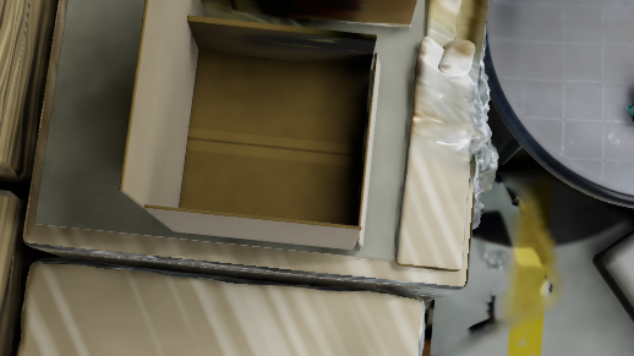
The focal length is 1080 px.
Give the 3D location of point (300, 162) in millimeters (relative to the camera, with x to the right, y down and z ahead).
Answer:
(-38, -37, 2488)

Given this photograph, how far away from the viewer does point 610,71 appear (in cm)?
278.2

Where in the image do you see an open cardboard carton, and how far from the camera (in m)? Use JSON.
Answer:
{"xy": [255, 131], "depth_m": 2.498}

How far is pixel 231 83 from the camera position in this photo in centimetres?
251.4

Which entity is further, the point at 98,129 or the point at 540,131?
the point at 540,131

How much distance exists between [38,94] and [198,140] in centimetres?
47.1

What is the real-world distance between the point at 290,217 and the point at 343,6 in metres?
0.490

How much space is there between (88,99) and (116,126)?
9.2cm

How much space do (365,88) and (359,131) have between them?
0.336 feet

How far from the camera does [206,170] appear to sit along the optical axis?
2484 millimetres

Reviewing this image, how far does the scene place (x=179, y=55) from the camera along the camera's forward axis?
2.238 m

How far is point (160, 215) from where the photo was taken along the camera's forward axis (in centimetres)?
213.2

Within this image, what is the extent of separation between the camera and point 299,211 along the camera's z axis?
2.471m

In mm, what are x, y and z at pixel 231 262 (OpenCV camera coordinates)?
(-193, 192, 2479)

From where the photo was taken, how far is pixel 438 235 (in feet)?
8.055

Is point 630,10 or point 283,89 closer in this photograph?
point 283,89

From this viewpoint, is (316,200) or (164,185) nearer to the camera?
(164,185)

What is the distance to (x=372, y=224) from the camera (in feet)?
8.117
